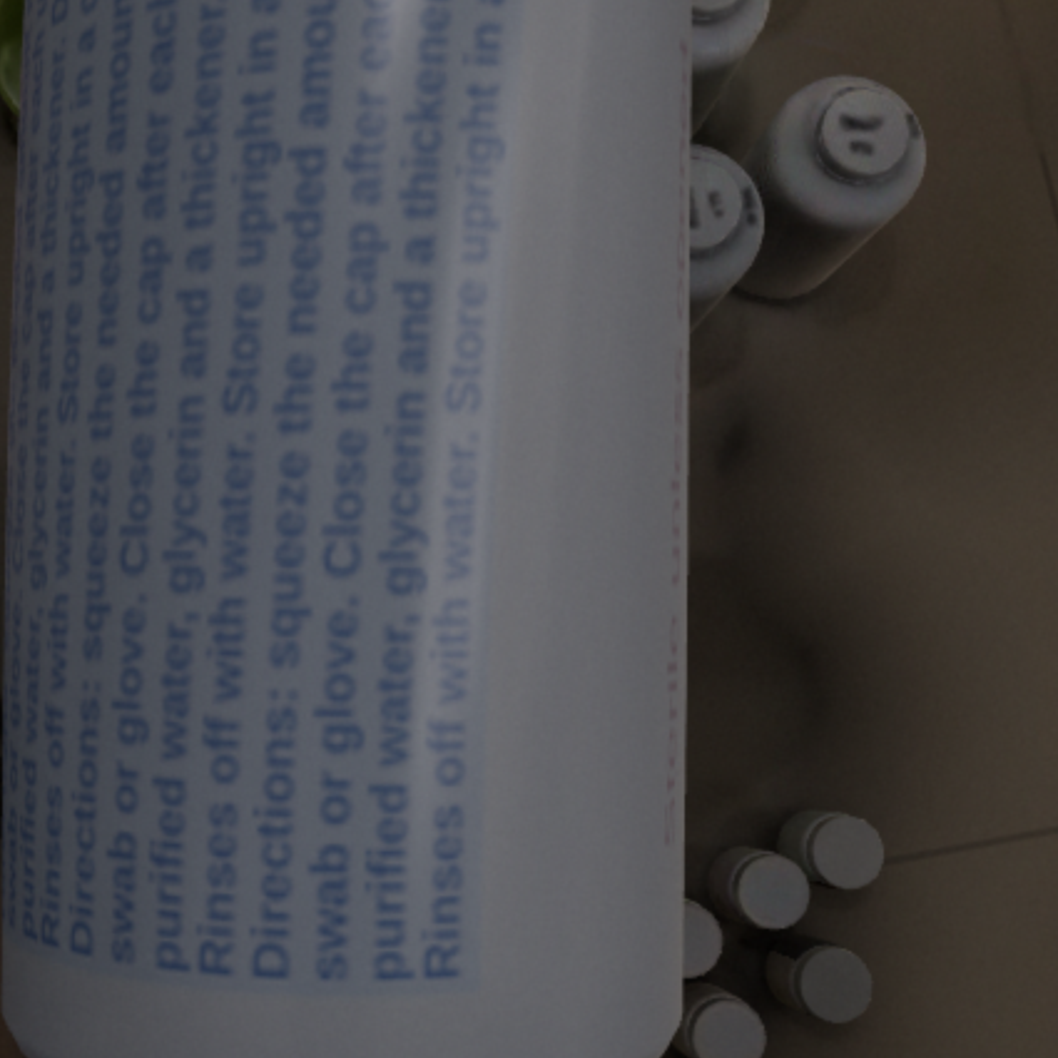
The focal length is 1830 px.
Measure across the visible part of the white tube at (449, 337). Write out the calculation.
Physical size ≈ 3.5 cm
Opposite edges: (10, 334), (689, 340)
Size in pixels = √((689 − 10)² + (340 − 334)²) = 679 px
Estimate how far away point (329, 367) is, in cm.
8.4
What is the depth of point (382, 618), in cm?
8.3
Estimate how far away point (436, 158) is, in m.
0.084
